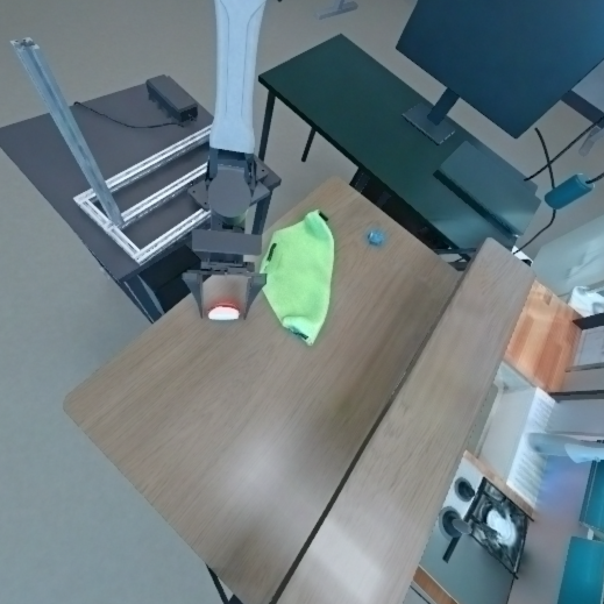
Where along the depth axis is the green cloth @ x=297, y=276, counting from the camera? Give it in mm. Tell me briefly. About 596 millimetres.
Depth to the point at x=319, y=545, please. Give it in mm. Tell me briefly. 322 millimetres.
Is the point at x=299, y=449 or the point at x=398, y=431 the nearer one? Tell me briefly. The point at x=398, y=431, I think.
